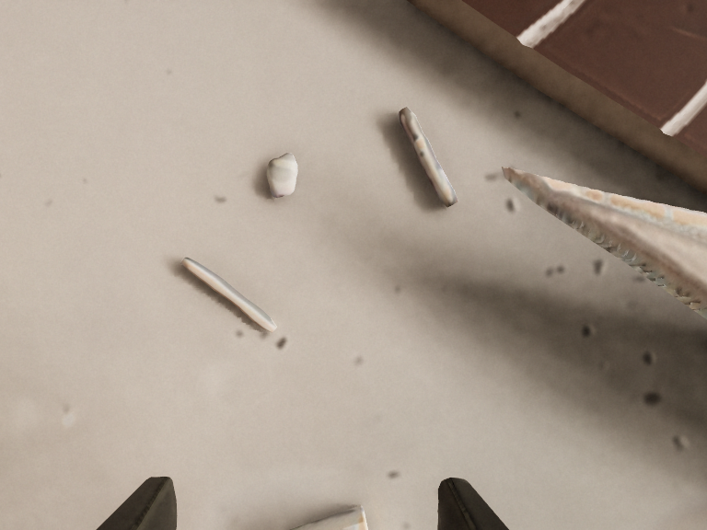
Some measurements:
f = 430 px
> What depth does the camera see the narrow blotchy strip at (435, 180) at (inches)? Answer in JSON.
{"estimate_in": 5.6}
> What depth does the camera see point (8, 244) at (inches)? Answer in JSON.
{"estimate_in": 5.3}
> What depth does the camera see point (217, 528) at (inches)? Answer in JSON.
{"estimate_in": 5.5}
> What depth does the camera see point (186, 68) at (inches)? Answer in JSON.
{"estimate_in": 5.5}
> What depth does the camera see point (295, 195) at (inches)? Answer in JSON.
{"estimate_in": 5.6}
> What depth does the camera see point (66, 429) at (inches)? Answer in JSON.
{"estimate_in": 5.4}
